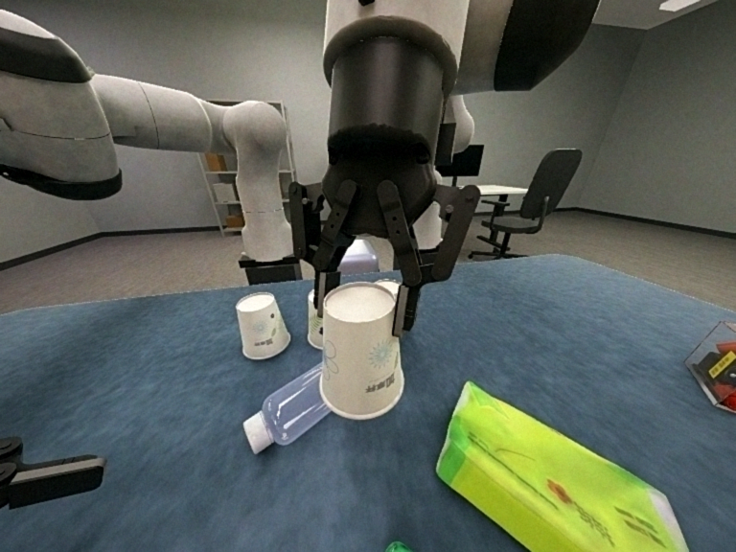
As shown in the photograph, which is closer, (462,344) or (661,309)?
(462,344)

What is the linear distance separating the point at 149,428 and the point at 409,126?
40.3 centimetres

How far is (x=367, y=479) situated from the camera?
8.41 inches

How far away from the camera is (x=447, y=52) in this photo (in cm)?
12.2

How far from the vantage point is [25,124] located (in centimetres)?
27.7

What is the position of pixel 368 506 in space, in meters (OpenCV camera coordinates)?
(0.000, 0.204, 0.197)

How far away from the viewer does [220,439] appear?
24.6cm

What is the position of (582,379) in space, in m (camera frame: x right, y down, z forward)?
(0.298, 0.145, 0.309)

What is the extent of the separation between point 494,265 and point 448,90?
60.2cm

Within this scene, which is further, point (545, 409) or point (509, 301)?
point (509, 301)

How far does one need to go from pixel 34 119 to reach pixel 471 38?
51.0 cm

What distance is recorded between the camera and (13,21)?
0.249 metres

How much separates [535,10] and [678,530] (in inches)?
14.79

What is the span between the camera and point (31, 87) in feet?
0.865

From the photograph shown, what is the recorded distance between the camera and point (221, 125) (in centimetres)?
53.2

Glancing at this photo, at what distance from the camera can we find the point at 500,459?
186 mm

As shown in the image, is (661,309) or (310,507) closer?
(310,507)
